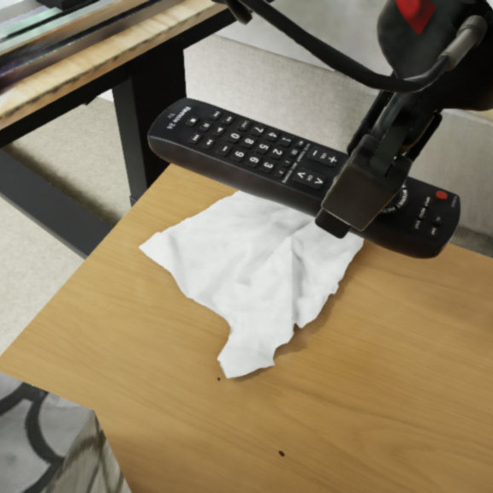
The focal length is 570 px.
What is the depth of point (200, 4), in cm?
77.4
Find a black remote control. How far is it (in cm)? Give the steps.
Pixel: (267, 155)
Edge pixels: (232, 187), (257, 120)
Size in pixels = √((257 − 232)² + (187 − 120)²) = 72 px
True size ≈ 5.2 cm
Depth = focal length × true size ÷ size in pixels = 570 × 5.2 ÷ 72 = 41.2 cm
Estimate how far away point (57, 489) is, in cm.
21.7
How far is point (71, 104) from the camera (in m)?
0.695
